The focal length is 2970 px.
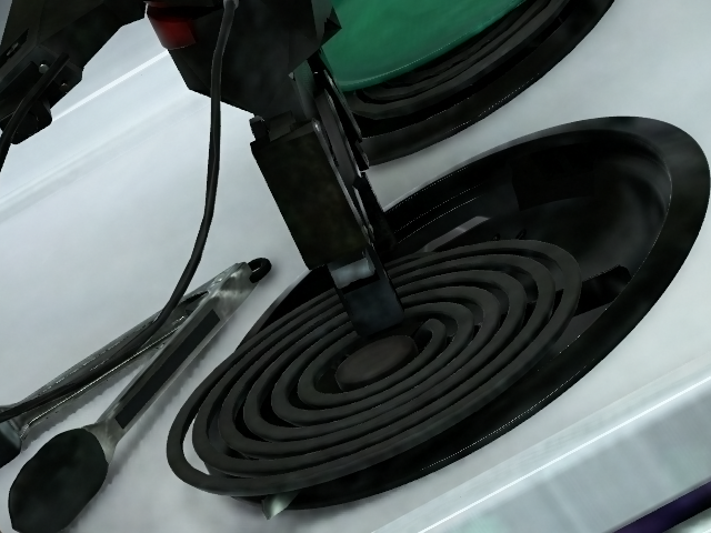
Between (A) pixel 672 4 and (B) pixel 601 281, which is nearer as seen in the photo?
(B) pixel 601 281

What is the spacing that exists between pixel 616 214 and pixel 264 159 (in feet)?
0.597

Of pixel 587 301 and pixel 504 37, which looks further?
pixel 504 37

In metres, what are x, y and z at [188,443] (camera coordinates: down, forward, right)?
(0.077, 1.292, -0.073)

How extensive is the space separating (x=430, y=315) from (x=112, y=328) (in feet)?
0.814

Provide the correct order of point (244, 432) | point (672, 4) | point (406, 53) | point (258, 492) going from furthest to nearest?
point (406, 53) → point (672, 4) → point (244, 432) → point (258, 492)

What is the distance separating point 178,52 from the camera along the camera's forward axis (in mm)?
1218

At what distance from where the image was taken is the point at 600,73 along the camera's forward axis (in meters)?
1.352

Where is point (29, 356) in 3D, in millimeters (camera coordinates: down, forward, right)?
(45, 1466, -161)

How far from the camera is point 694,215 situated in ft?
3.893

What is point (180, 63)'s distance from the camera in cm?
122.3

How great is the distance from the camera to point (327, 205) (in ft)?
3.893

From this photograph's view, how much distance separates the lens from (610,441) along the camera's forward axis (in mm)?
1086

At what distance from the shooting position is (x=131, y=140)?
63.35 inches

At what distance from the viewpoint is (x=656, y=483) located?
1094 mm

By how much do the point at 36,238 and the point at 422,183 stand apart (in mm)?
299

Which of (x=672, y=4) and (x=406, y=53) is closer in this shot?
(x=672, y=4)

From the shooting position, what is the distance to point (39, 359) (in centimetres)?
145.8

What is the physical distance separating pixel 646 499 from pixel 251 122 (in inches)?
9.79

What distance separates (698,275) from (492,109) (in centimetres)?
25.5

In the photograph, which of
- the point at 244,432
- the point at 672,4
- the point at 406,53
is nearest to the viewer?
the point at 244,432

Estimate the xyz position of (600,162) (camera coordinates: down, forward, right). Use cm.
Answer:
(-4.5, 129.4, 10.7)
